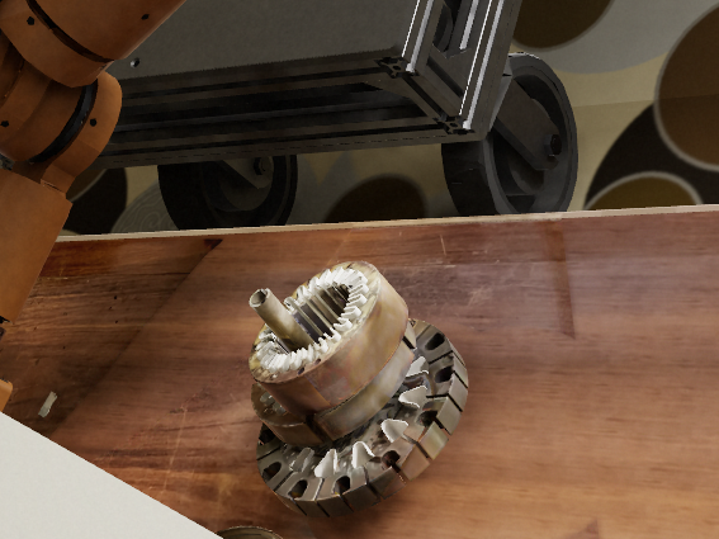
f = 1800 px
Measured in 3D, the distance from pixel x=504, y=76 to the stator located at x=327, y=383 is 60.7 cm.
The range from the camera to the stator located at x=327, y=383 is 100.6 cm.
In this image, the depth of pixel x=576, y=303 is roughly 105.6 cm.
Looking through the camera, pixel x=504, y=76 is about 155.0 cm away.
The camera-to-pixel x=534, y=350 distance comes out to 105.7 cm.
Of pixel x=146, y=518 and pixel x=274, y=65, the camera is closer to pixel x=146, y=518.
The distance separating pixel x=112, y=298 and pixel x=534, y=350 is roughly 36.3 cm.
